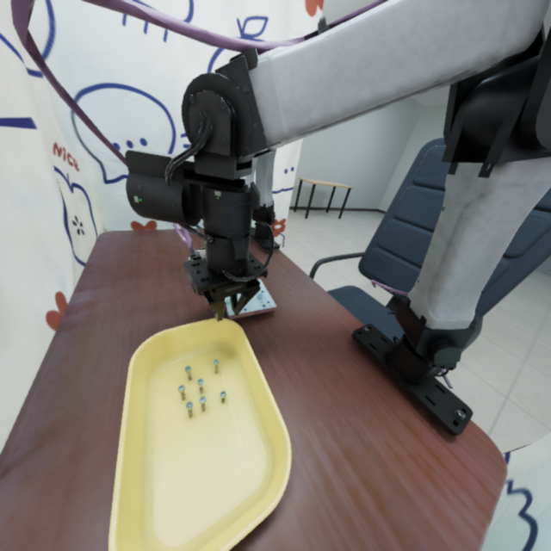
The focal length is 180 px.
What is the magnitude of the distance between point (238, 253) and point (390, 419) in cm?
35.6

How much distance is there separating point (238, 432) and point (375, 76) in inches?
15.71

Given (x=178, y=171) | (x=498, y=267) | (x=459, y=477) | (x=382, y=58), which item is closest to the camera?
(x=382, y=58)

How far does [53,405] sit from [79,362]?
0.203ft

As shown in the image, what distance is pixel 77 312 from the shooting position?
1.202ft

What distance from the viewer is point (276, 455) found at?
219 millimetres

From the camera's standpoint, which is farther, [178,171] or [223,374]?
[223,374]

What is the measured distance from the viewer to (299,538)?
18.7 cm

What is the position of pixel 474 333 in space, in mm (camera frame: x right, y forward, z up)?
(698, 633, -203)

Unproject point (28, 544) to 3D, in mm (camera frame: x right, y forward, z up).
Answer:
(-222, 163, -242)

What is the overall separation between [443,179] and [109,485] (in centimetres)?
121.0

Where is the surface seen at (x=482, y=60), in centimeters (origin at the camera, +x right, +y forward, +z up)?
(14.0, 12.3, 14.6)

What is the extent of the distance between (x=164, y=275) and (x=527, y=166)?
0.632 meters

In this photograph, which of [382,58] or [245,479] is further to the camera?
[245,479]

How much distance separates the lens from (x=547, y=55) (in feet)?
0.360

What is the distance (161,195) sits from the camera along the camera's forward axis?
0.611ft

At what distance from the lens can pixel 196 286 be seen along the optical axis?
21.2 cm

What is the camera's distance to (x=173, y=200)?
0.187 meters

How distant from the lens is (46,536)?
0.549 ft

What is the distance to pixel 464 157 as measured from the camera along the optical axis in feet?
0.603

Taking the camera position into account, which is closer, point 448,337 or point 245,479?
point 245,479

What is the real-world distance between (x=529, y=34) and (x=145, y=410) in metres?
0.487

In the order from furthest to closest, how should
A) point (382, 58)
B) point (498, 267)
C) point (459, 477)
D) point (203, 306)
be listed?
point (498, 267) > point (203, 306) > point (459, 477) > point (382, 58)
